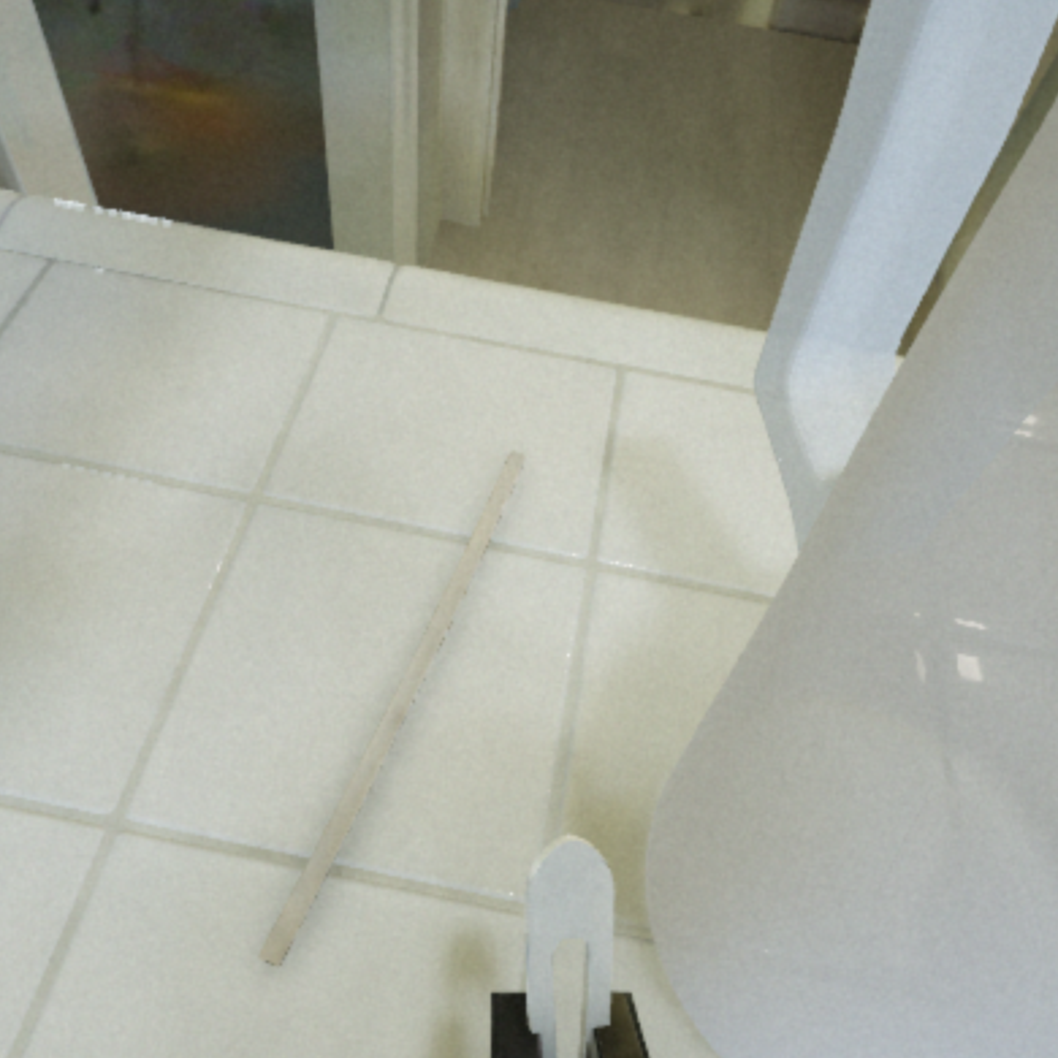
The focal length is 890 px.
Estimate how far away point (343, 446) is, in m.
0.307
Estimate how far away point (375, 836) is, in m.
0.235
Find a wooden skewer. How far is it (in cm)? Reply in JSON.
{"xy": [375, 747], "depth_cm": 24.5}
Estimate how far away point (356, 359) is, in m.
0.330
